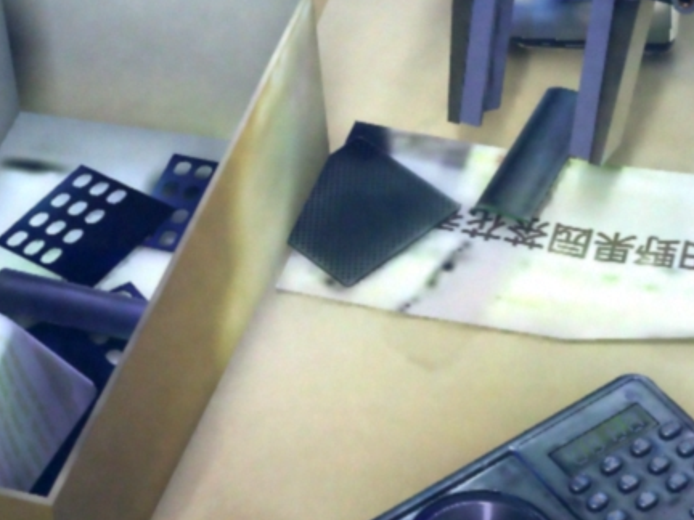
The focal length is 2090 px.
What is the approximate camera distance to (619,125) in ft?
2.342

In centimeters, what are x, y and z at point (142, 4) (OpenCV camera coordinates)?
(-7.1, -8.9, 72.7)

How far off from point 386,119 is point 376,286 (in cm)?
8.7

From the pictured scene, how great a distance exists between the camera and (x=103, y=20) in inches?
29.03

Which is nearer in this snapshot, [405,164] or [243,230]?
[243,230]

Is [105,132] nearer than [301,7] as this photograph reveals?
No

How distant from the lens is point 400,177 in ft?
2.454

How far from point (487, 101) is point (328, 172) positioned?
0.208ft

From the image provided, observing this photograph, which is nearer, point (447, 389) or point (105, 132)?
point (447, 389)

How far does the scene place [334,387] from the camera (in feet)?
2.251

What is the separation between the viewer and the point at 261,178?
684 mm

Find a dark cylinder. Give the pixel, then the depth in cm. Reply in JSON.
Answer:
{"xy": [77, 302], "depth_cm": 69.5}

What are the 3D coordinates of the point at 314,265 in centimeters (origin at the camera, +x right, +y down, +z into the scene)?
(-1.1, 0.2, 72.3)

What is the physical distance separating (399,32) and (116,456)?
271mm

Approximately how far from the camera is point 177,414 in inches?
25.61

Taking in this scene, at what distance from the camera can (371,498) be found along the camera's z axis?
0.654 metres

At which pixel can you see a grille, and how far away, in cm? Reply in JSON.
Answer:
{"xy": [373, 223], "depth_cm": 73.2}

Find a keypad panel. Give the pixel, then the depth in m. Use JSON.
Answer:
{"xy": [188, 183], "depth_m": 0.745}

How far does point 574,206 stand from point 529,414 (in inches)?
3.79

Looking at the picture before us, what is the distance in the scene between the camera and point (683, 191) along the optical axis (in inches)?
29.08
